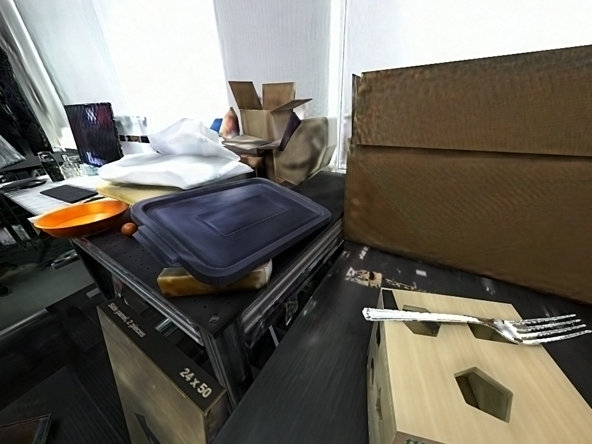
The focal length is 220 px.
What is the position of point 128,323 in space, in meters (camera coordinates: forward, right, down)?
(0.509, -0.381, 0.230)

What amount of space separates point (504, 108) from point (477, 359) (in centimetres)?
37.3

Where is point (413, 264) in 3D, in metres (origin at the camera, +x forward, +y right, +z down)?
(0.530, 0.279, 0.102)

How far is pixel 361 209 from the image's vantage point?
569 mm

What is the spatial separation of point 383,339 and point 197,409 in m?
0.332

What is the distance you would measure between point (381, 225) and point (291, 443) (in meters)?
0.445

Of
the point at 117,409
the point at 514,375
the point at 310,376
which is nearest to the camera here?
the point at 514,375

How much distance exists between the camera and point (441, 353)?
203mm

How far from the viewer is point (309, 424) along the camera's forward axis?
0.892 ft

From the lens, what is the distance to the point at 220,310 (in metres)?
0.336

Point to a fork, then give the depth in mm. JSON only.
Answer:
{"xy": [384, 314], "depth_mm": 242}

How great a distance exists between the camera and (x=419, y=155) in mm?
449

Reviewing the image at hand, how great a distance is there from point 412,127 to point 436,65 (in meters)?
0.096

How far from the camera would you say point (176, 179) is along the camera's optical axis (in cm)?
47.5

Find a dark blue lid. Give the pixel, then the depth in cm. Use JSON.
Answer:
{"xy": [269, 212], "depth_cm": 51.5}

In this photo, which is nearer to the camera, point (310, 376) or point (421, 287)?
point (310, 376)

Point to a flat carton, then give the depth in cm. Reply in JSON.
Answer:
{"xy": [189, 414], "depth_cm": 38.2}

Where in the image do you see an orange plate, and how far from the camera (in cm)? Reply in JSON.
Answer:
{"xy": [55, 225], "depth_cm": 56.8}

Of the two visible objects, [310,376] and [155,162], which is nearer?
[310,376]

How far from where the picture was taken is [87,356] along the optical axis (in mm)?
1119

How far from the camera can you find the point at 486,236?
1.466 ft
